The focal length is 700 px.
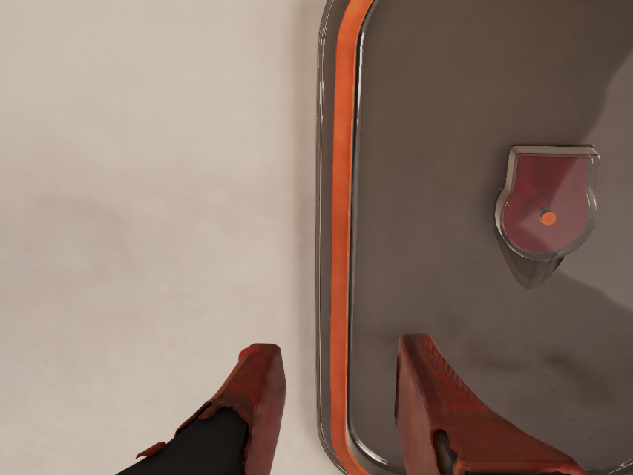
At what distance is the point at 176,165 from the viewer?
0.241m

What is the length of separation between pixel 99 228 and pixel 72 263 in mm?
19

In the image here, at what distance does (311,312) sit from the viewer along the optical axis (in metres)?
0.264

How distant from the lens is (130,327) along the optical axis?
26.9 cm

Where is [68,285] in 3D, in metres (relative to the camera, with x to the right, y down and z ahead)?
(-0.092, 0.018, 0.262)

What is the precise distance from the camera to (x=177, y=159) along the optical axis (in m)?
0.240

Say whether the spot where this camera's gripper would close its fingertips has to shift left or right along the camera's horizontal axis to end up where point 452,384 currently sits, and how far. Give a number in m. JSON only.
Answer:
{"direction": "right", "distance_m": 0.023}

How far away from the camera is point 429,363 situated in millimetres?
157

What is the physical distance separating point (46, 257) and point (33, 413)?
73mm

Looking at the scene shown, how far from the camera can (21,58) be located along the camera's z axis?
0.228 meters

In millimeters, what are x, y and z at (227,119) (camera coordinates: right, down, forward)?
(-30, -40, 234)

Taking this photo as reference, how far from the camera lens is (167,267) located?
0.846ft

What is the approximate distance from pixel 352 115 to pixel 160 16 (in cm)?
6.8

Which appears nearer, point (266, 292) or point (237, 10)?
point (237, 10)

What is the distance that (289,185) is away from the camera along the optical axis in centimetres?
24.3

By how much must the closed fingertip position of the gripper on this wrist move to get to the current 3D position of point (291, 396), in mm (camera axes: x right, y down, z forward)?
(-16, 28, 100)

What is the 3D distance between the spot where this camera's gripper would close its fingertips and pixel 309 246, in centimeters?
7.9

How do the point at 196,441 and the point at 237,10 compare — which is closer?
the point at 196,441

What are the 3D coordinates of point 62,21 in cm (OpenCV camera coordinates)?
(-8.0, -6.8, 22.2)

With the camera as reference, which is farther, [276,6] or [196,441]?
[276,6]

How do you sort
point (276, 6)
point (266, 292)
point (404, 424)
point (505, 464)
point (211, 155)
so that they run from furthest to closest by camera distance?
point (266, 292) → point (211, 155) → point (276, 6) → point (404, 424) → point (505, 464)

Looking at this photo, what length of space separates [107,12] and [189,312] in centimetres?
11.0

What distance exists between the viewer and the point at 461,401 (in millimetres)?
140

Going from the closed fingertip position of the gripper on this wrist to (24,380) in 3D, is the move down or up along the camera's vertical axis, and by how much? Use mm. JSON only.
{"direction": "down", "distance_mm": 21}

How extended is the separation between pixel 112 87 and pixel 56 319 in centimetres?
9.4

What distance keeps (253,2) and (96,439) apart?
0.188 meters

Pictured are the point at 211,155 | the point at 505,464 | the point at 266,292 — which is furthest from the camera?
the point at 266,292
